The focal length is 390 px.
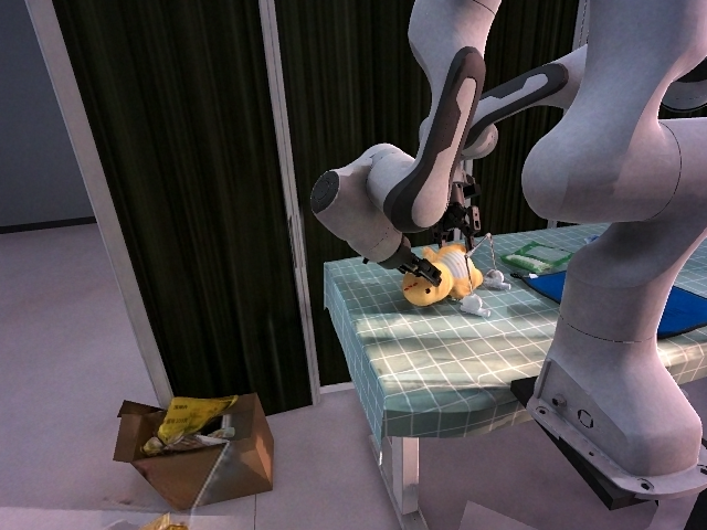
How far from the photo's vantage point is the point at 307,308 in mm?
1458

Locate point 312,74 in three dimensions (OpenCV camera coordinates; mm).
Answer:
(-124, -569, 1172)

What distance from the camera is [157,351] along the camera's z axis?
4.360 ft

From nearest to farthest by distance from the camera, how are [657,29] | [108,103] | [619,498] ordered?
[657,29]
[619,498]
[108,103]

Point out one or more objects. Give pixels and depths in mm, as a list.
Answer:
- yellow bag (181, 410): 1309 mm
- open carton (200, 470): 1223 mm

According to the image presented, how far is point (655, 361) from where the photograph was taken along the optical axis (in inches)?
19.08

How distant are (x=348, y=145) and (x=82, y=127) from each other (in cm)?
73.6

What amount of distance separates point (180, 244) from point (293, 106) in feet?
1.809

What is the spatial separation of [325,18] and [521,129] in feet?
2.565

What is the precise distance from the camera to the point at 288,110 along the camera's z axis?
119.9cm

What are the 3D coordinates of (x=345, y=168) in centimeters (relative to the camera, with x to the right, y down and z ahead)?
(-1.3, -15.3, 62.3)

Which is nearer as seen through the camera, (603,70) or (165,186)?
(603,70)

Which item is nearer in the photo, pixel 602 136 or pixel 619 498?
pixel 602 136

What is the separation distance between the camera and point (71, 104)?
997mm

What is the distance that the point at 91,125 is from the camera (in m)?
1.048

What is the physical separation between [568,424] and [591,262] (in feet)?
0.731

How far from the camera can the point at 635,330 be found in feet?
1.526

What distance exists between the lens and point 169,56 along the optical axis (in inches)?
41.07
